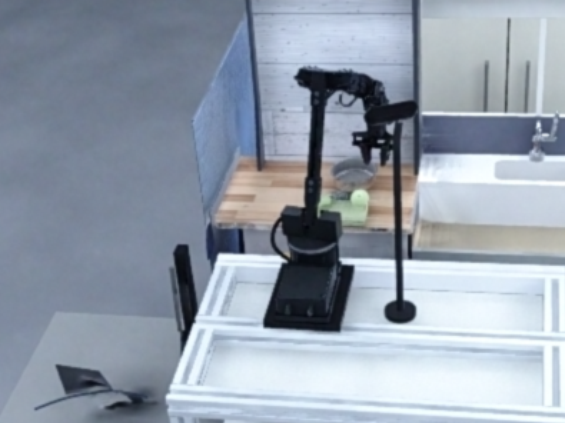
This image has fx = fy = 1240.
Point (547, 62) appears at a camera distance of 3.10 m.
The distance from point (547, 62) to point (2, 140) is 1.82 m.
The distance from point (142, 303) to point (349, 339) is 1.13 m.
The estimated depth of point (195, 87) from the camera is 4.24 m.
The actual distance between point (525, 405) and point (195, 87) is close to 2.41 m.
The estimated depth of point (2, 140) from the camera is 4.03 m.
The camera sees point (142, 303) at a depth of 3.21 m.
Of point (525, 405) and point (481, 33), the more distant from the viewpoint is point (481, 33).
